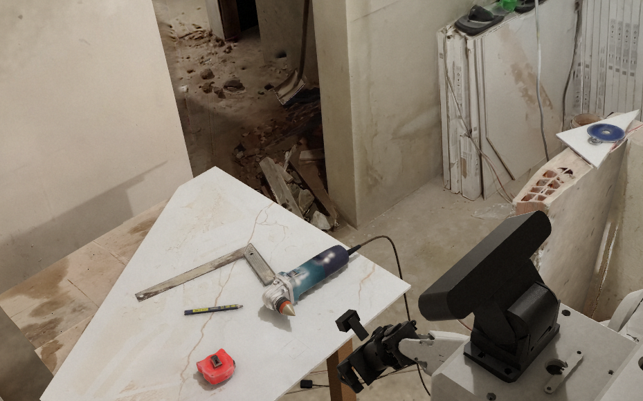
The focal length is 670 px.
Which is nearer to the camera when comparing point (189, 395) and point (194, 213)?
point (189, 395)

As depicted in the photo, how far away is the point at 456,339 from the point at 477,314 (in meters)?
0.513

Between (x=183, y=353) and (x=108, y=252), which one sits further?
(x=108, y=252)

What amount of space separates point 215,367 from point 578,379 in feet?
3.239

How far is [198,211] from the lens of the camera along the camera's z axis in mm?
2021

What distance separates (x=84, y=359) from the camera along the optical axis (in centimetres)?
159.8

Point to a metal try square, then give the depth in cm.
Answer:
[259, 268], 178.6 cm

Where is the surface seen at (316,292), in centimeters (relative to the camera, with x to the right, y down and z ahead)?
(-1.2, 23.8, 171.3)

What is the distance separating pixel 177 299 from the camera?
1732mm

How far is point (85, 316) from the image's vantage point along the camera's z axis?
1728 millimetres

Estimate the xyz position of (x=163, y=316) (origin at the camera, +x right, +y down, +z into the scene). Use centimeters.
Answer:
(-40.0, 29.6, 168.8)

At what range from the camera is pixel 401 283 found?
67.60 inches

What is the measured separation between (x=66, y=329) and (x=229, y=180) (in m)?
0.686

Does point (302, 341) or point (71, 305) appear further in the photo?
point (71, 305)

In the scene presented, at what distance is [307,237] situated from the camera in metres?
1.886

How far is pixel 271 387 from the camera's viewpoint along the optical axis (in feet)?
4.897

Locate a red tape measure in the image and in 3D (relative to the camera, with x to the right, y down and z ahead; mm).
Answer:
(216,373), at (-235, 389, 1493)

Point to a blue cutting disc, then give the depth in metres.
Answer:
(613,131), 2.152 metres

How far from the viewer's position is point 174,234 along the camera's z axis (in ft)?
6.370

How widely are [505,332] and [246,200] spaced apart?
1451 millimetres
